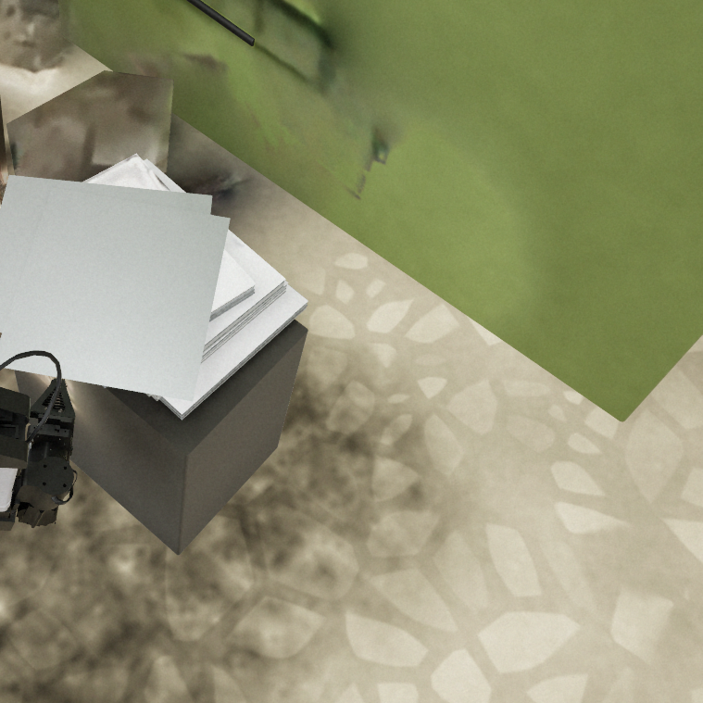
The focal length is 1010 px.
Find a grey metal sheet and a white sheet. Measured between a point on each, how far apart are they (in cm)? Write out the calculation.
Grey metal sheet: at (129, 279), depth: about 170.1 cm
White sheet: at (133, 169), depth: about 184.1 cm
Offset in the image plane: about 19.9 cm
Depth offset = 184.1 - 170.1 = 14.0 cm
Straight-line distance = sqrt(offset in the image plane^2 + depth offset^2) = sqrt(19.9^2 + 14.0^2) = 24.3 cm
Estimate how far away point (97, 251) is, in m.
1.729
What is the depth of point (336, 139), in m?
2.366
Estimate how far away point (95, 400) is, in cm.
179.8
